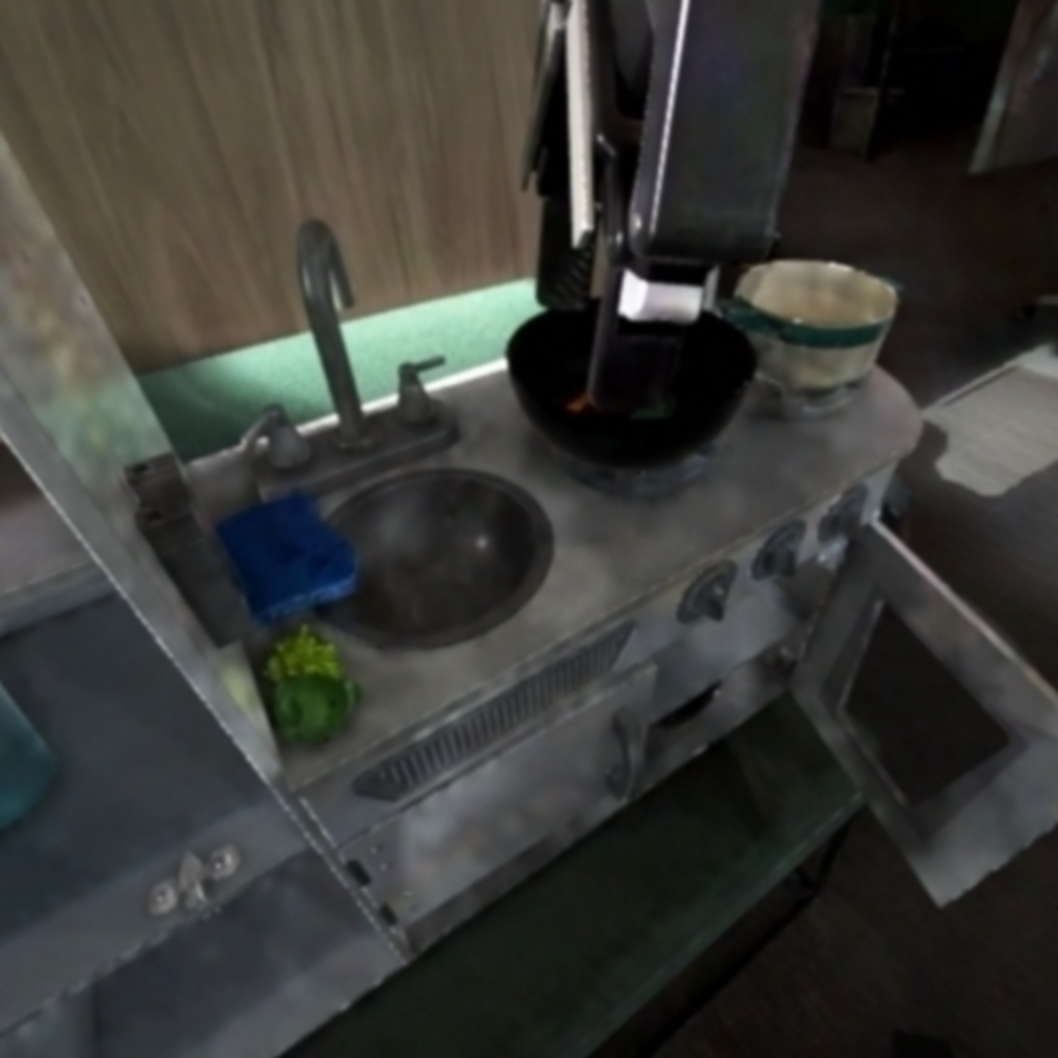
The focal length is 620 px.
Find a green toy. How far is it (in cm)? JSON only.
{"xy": [320, 698], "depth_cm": 29.9}
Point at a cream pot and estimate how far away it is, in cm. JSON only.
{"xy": [845, 308], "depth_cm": 55.0}
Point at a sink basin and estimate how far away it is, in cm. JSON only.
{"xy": [415, 598], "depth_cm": 46.6}
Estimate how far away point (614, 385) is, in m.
0.168
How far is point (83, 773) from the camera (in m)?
0.393
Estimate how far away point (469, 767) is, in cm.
40.1
